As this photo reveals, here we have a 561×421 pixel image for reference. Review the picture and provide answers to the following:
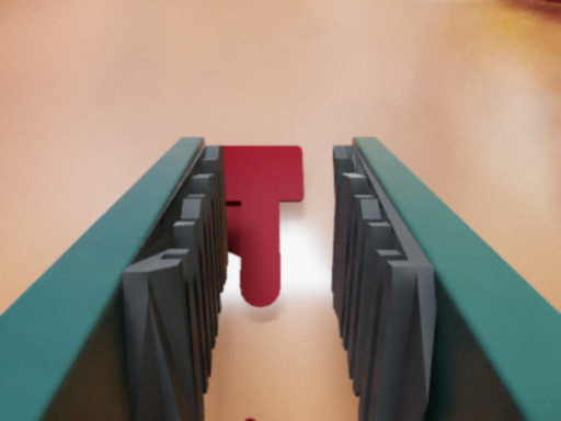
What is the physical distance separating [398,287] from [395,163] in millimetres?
29

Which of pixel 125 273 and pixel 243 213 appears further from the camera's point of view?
pixel 243 213

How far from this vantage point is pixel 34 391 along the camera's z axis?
0.081ft

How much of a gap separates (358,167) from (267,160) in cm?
3.8

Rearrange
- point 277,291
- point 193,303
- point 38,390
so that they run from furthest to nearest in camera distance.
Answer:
point 277,291 → point 193,303 → point 38,390

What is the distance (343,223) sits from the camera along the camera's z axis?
6.2cm

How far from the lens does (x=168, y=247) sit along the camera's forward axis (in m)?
0.044

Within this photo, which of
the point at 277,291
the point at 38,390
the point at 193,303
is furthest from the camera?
the point at 277,291

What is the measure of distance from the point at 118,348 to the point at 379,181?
1.43 inches

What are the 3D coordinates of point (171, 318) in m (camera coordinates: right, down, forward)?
(-0.010, 0.010, 0.040)

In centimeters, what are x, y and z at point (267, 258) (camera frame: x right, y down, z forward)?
(-0.3, 1.0, 8.9)

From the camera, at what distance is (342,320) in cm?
6.5

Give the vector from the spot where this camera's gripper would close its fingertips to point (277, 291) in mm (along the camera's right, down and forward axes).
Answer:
(0, 17, 6)

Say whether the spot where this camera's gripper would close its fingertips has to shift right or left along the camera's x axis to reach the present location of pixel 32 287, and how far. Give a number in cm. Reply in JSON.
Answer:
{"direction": "left", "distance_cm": 1.9}

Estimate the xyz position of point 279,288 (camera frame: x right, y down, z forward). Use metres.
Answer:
(0.000, 0.015, 0.087)

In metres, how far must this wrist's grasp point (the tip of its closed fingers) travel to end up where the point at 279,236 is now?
0.012

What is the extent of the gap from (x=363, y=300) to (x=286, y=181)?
0.051 m

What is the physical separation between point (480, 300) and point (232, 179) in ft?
0.228

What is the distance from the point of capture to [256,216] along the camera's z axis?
0.093 meters

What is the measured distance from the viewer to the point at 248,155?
0.099 meters

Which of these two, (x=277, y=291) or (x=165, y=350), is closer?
(x=165, y=350)

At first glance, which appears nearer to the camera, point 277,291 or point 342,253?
point 342,253

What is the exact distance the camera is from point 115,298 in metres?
0.034

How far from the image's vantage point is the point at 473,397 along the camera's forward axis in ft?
0.097

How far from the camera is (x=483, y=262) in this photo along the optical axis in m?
0.038
